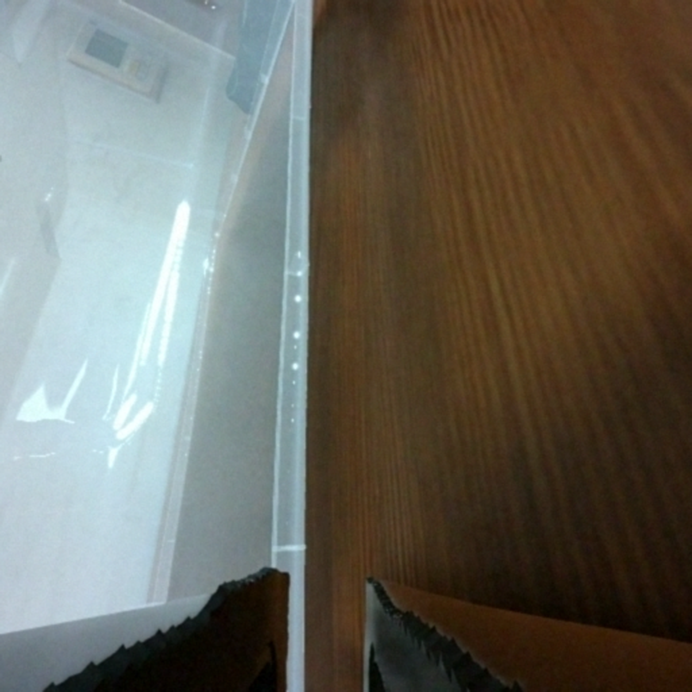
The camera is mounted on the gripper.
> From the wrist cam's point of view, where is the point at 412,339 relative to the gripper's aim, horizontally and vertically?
18 millimetres right, 54 millimetres up
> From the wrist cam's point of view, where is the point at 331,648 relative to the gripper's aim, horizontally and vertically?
0 millimetres right, 16 millimetres down
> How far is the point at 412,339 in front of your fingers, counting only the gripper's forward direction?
approximately 7 millimetres
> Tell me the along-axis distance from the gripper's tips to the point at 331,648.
approximately 18 millimetres
